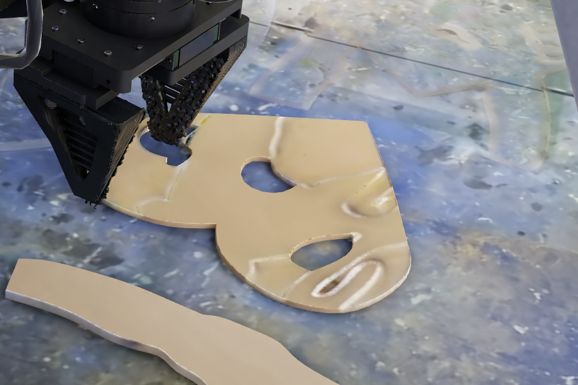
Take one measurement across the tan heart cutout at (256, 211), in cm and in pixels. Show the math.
Actual span ≈ 15.8 cm
Edge pixels: (103, 203), (401, 220)
Span in the image = √((401 - 103)² + (220 - 203)²) = 298 px
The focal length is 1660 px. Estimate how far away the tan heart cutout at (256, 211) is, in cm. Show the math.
Depth = focal length · actual span / span in the image = 1660 · 15.8 / 298 = 88.0 cm
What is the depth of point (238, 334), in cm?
79.1
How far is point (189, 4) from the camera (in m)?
0.81
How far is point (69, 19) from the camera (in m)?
0.81
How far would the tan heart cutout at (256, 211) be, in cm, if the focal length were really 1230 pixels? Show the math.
Depth = focal length · actual span / span in the image = 1230 · 15.8 / 298 = 65.2 cm
